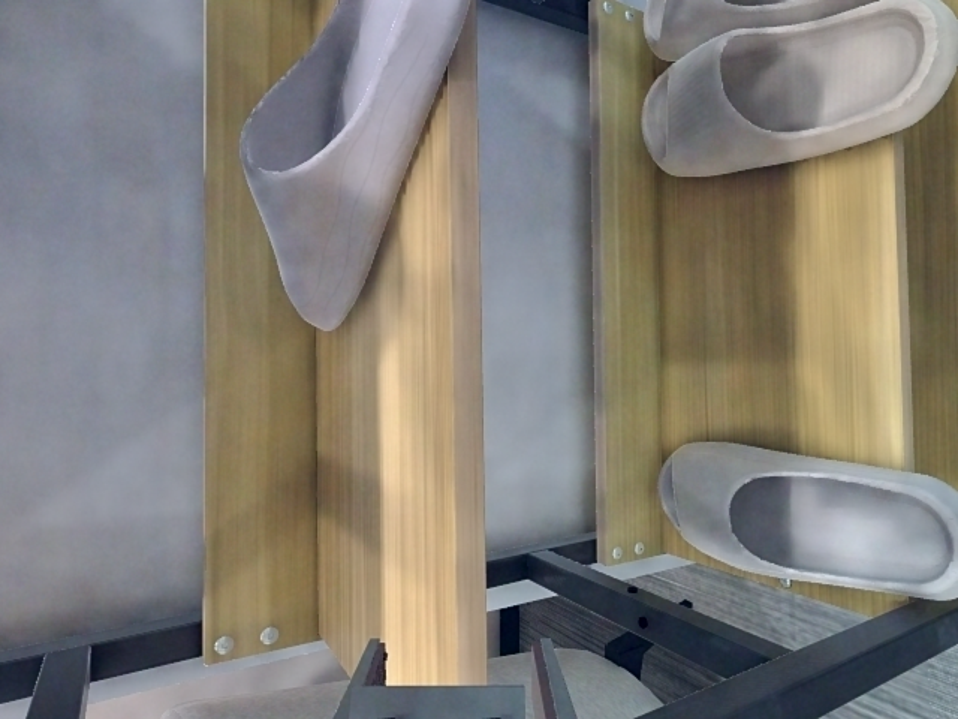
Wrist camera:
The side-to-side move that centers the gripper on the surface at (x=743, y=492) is 245 mm right.
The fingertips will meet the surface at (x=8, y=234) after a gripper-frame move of 319 mm left, 188 mm up and 213 mm forward.
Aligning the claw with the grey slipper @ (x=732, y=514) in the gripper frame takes 240 mm right and 43 mm down.
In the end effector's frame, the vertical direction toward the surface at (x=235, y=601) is down.
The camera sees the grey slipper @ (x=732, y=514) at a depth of 549 mm.
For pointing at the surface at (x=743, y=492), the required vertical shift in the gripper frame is down.
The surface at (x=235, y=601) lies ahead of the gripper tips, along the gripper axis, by 224 mm.
